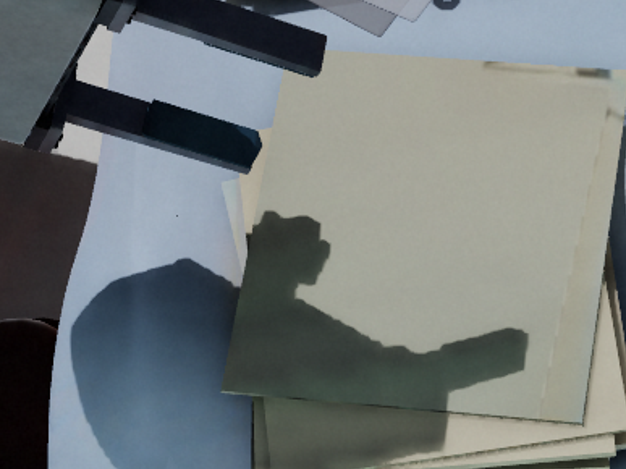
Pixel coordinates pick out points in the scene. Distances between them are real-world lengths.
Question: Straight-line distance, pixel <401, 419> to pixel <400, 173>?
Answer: 0.13 m

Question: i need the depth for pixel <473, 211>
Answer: 1.63 m

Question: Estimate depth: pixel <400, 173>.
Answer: 1.64 m

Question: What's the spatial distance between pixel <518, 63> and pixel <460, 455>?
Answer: 0.21 m

